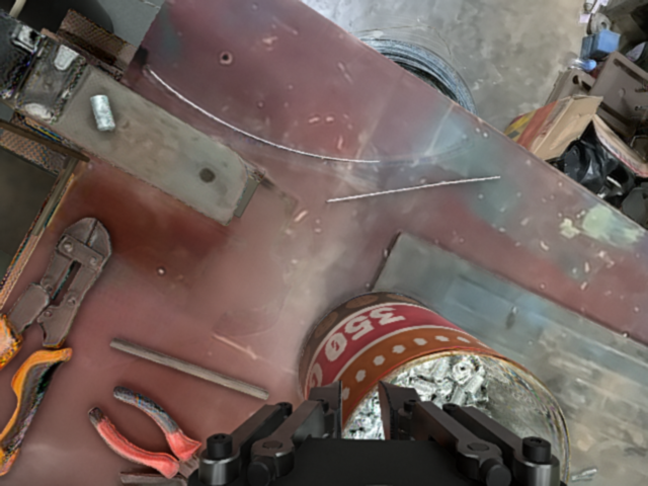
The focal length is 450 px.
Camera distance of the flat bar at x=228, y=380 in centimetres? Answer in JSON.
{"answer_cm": 39.1}
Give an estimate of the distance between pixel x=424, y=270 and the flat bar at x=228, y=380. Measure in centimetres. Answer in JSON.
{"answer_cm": 20.0}
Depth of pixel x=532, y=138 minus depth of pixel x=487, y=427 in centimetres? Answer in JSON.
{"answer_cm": 99.9}
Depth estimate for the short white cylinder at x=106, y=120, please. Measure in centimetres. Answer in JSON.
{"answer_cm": 26.1}
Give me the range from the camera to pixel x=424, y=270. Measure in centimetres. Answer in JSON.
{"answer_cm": 41.2}
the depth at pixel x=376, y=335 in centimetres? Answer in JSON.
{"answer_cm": 30.3}
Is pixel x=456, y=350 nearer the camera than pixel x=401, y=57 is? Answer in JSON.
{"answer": true}
